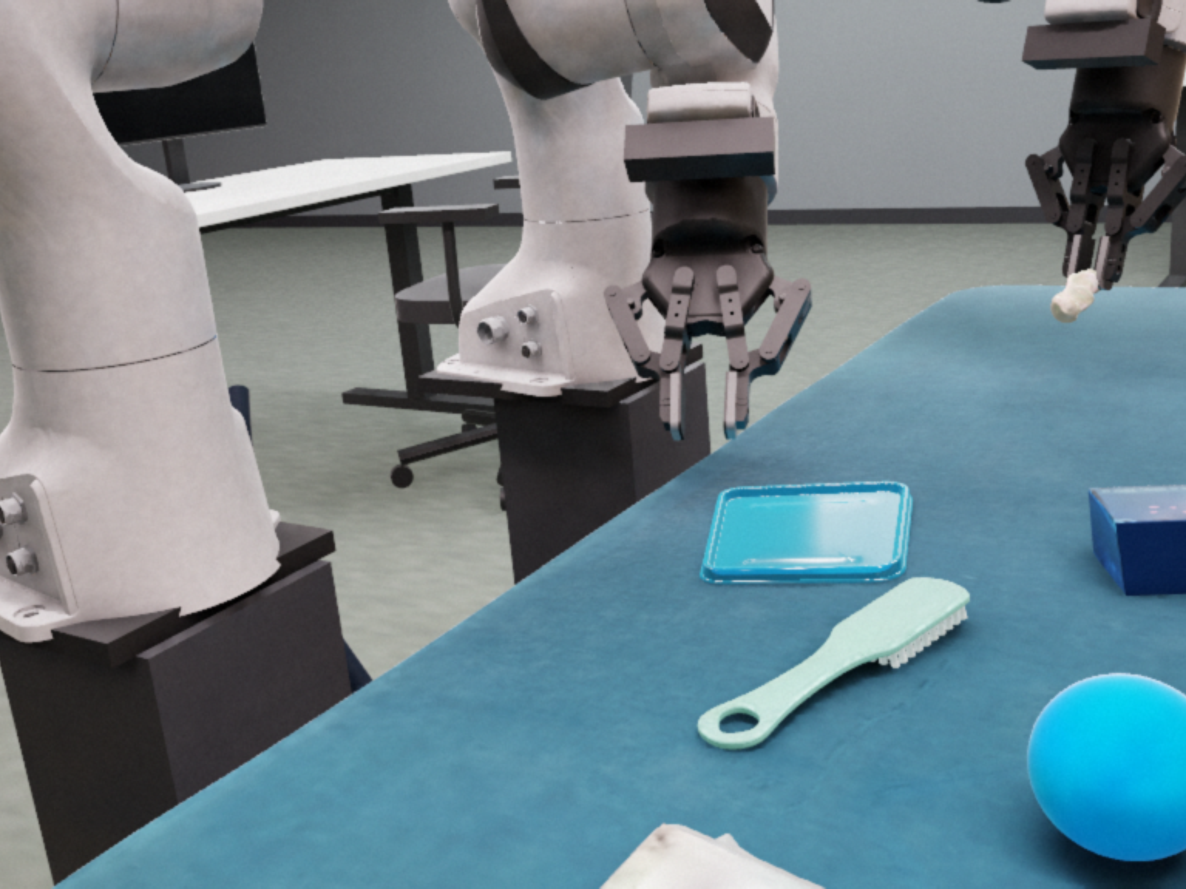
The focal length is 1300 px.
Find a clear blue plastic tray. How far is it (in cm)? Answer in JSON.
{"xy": [819, 527], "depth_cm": 76.1}
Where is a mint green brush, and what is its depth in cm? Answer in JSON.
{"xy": [933, 610], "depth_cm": 61.2}
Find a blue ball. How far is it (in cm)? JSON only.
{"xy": [1168, 766], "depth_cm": 41.9}
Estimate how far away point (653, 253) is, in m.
0.838
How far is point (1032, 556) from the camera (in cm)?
70.5
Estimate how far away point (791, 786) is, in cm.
51.2
